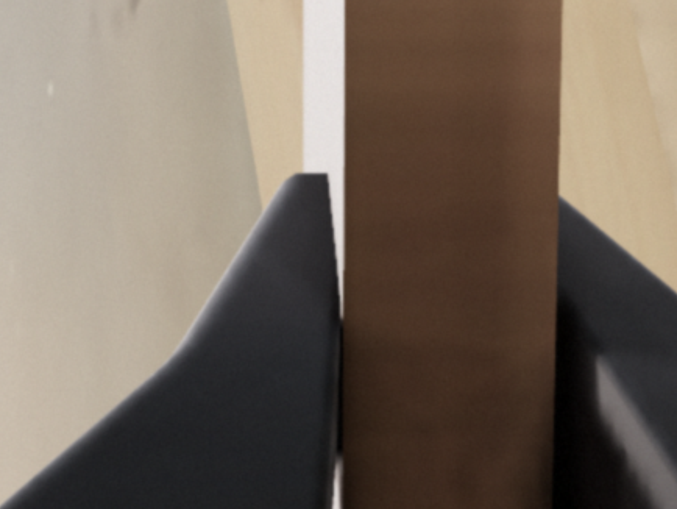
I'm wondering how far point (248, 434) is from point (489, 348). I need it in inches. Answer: roughly 0.7 in
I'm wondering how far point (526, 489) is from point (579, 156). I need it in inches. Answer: roughly 8.1 in
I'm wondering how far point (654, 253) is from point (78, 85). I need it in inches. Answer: roughly 16.7 in
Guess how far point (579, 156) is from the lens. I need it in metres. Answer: roughly 0.286 m
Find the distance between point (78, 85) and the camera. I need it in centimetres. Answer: roughly 66.0 cm
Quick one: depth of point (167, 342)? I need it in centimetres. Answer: roughly 59.2 cm
